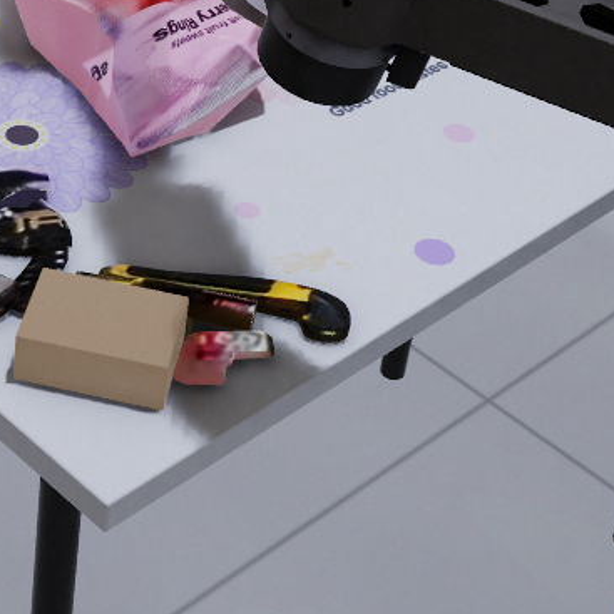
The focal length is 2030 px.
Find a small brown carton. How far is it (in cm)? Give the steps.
Location: (67, 335)
Edge pixels: (87, 394), (112, 281)
Span in pixels = √((112 − 87)² + (394 − 281)²) = 116 px
True span ≈ 6.8 cm
Distance = focal length × true span / span in pixels = 2030 × 6.8 / 116 = 119.0 cm
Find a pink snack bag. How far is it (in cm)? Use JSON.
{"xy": [101, 12], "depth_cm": 131.8}
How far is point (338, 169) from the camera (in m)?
1.295
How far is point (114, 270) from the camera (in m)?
1.189
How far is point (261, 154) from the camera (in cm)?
130.4
